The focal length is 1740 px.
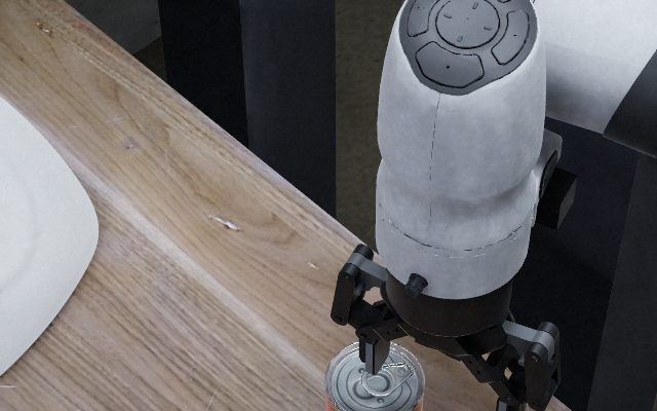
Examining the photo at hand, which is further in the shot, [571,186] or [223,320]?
[223,320]

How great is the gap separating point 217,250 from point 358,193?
1.168 metres

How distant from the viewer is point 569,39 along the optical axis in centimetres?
91.7

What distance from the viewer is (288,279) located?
1.351m

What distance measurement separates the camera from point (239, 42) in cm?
185.5

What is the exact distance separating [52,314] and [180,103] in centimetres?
23.8

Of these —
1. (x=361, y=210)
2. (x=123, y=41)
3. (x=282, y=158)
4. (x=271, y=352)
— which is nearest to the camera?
(x=271, y=352)

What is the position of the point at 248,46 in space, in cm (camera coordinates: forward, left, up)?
(186.5, 8.5, 17.0)

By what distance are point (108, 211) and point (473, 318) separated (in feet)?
1.568

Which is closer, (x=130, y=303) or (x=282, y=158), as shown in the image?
(x=130, y=303)

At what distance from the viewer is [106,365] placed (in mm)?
1302

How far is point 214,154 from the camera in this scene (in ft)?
4.698

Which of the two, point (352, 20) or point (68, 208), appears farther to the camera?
point (352, 20)

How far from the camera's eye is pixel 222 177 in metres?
1.417

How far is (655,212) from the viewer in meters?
1.563

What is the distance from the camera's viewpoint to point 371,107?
8.644ft

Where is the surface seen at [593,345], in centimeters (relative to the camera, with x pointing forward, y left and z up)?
(167.6, -25.6, -13.5)

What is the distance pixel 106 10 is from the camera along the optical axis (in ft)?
8.525

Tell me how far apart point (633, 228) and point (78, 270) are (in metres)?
0.507

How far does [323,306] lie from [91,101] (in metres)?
0.291

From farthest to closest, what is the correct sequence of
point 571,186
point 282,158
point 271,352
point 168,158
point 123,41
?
point 123,41, point 282,158, point 168,158, point 271,352, point 571,186

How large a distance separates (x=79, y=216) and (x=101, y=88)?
0.164 meters

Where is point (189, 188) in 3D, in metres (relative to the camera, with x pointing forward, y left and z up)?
(1.409, 0.113, 0.014)
